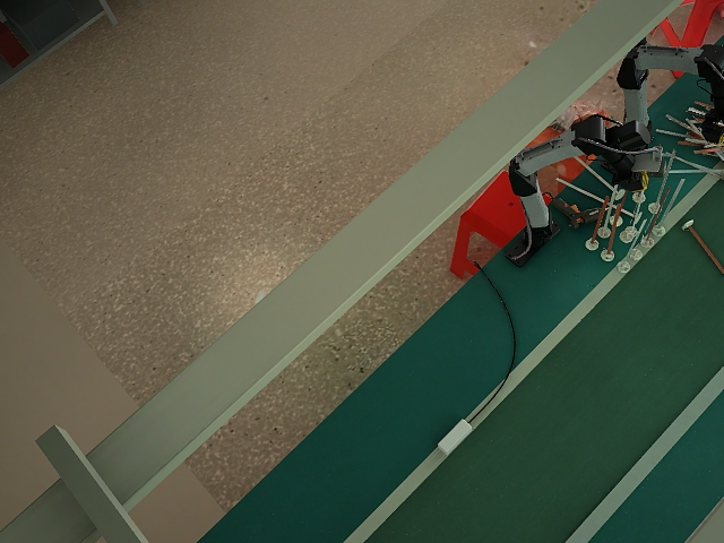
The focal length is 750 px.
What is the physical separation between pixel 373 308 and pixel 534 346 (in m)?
1.050

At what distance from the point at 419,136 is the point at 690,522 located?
2.143 m

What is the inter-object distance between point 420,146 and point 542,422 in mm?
1739

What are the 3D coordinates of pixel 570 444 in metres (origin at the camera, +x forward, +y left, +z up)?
(2.126, -0.589, -0.487)

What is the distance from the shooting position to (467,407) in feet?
7.236

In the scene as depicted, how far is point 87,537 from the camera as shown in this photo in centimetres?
122.0

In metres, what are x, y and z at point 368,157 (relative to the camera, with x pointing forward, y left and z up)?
(3.562, -0.029, 0.538)

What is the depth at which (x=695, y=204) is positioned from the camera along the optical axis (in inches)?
94.98

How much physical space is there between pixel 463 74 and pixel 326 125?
2.365 ft

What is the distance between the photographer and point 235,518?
2154mm

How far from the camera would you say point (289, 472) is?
219.3 centimetres

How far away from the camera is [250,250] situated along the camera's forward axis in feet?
11.216

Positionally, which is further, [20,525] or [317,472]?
[317,472]

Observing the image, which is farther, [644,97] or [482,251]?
[482,251]

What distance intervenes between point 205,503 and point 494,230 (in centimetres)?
152.8

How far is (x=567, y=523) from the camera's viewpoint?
203.2 centimetres

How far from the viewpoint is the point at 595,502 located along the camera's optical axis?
2045mm

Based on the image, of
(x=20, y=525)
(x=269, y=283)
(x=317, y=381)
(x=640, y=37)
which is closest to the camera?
(x=20, y=525)

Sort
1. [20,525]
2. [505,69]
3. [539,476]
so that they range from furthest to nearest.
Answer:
[505,69]
[539,476]
[20,525]

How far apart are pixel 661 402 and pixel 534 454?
392mm

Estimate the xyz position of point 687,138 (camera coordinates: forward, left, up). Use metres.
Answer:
(2.464, -1.064, 0.435)

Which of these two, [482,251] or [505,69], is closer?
[482,251]

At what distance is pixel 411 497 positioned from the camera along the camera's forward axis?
2.121 m
